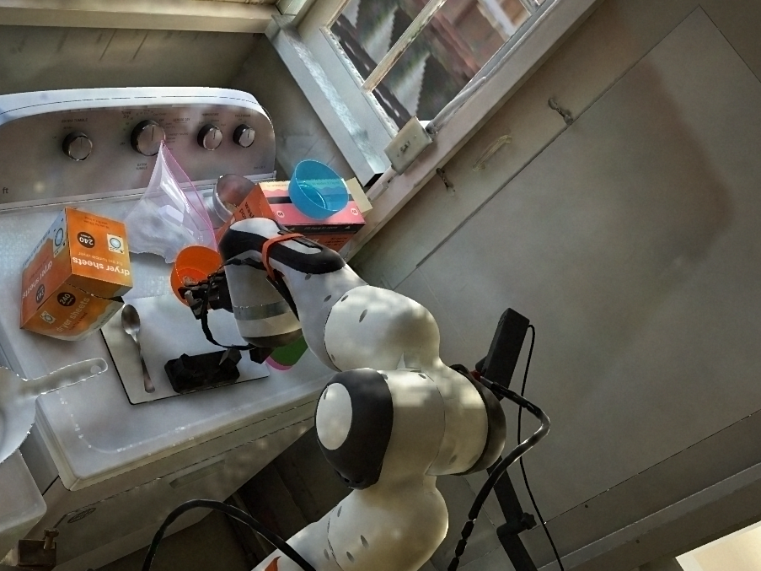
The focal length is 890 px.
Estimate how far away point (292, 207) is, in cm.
165.6
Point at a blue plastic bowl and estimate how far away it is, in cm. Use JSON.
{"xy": [315, 202], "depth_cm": 170.0}
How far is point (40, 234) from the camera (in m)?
1.577
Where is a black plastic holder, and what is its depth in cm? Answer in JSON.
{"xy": [176, 373], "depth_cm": 154.9}
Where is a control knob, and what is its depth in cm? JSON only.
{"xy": [142, 131], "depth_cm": 165.6}
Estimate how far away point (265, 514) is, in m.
2.554
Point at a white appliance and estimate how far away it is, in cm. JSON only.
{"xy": [205, 475], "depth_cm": 179.7}
